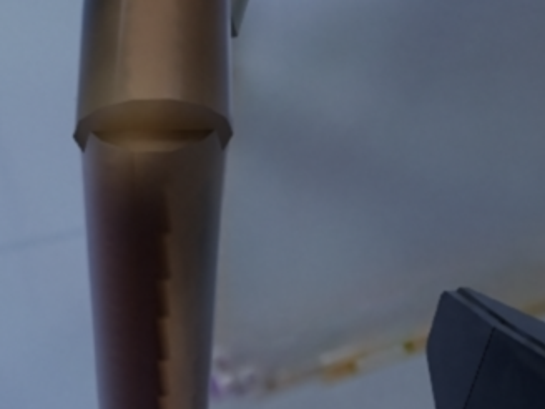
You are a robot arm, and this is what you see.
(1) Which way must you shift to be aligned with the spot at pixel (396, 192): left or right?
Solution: The answer is right.
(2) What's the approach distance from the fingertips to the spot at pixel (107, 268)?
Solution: 7.6 centimeters from the fingertips.
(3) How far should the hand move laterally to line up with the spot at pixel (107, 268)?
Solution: I'd say 0.3 centimeters right.
